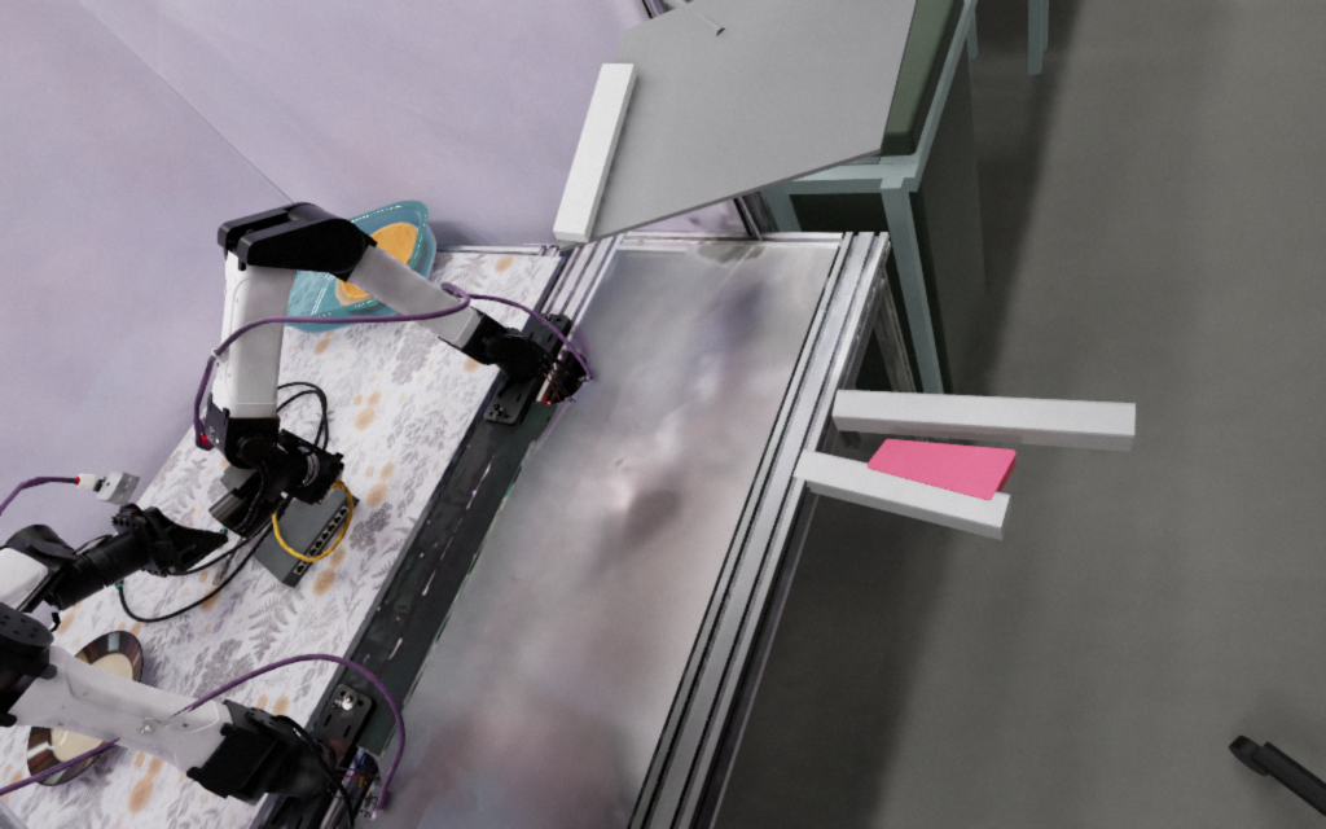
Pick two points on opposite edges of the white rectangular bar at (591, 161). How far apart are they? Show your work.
True span: about 18.7 cm
Opposite edges: (569, 240), (620, 63)
Span in pixels = sqrt((620 - 569)^2 + (240 - 63)^2) = 184 px
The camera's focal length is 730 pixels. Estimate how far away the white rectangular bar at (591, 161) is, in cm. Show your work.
Distance from the camera = focal length * true span / span in pixels = 730 * 18.7 / 184 = 74.2 cm
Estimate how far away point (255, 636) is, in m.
1.086
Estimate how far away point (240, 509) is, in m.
0.874
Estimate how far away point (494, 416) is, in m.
1.108
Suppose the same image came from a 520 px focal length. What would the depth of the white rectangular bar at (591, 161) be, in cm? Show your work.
Distance from the camera = focal length * true span / span in pixels = 520 * 18.7 / 184 = 52.8 cm
